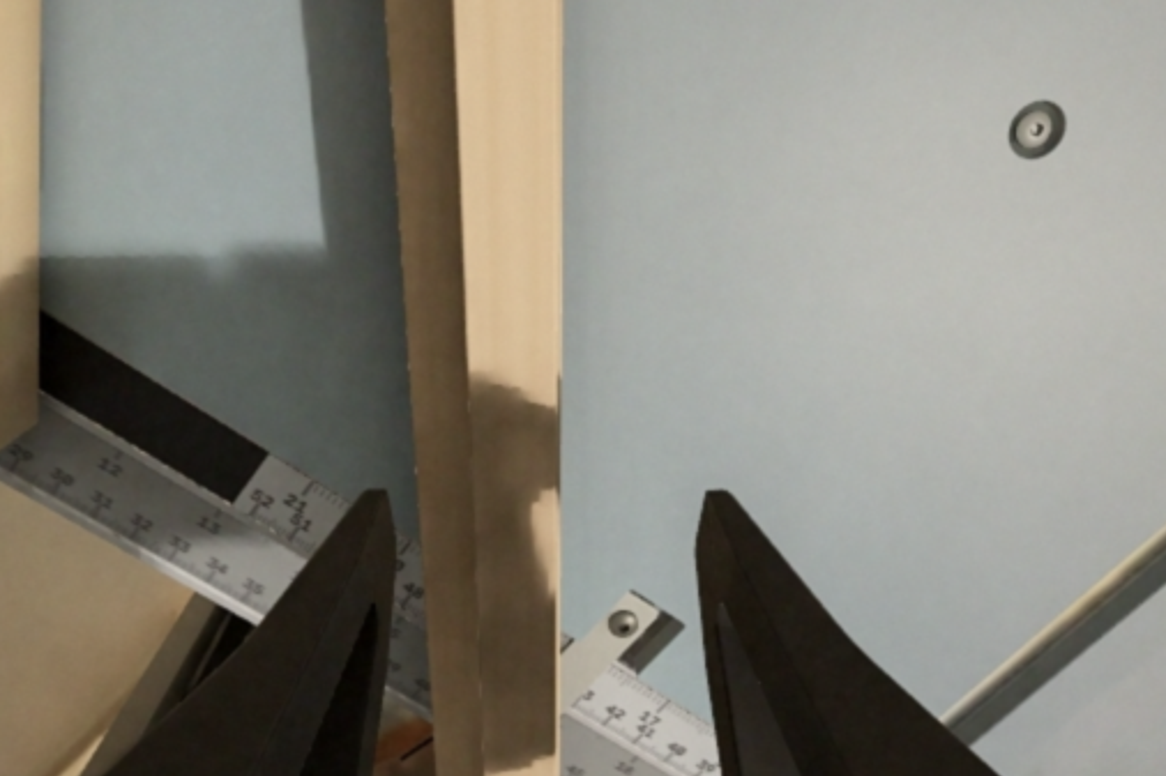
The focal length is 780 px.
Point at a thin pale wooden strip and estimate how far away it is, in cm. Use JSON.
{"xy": [515, 24], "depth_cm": 9.4}
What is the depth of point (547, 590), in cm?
12.1
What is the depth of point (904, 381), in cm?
16.3
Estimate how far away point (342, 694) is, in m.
0.098
